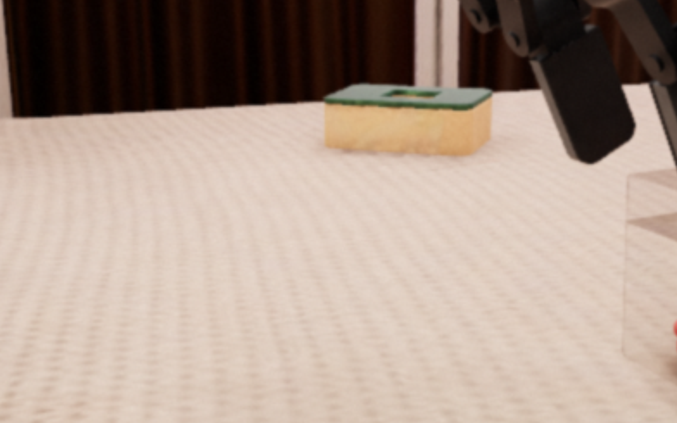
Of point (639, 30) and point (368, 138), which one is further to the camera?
point (368, 138)

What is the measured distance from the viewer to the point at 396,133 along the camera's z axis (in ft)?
2.21

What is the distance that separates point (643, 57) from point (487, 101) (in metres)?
0.45

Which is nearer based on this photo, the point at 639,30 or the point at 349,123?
the point at 639,30

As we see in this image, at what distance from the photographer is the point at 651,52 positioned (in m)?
0.24

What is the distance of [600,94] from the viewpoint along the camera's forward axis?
0.30 metres

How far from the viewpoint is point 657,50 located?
0.768ft

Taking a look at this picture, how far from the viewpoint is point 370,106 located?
0.68 metres

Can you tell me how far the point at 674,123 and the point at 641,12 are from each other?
0.03 metres

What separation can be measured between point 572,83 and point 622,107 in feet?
0.07

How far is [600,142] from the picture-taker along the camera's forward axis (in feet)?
0.99

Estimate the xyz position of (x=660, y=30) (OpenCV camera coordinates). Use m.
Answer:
(0.075, -0.042, 0.230)

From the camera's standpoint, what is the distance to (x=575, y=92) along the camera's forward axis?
0.968ft

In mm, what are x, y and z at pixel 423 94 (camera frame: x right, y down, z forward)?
(60, -83, 707)

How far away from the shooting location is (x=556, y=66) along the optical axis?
0.29 m
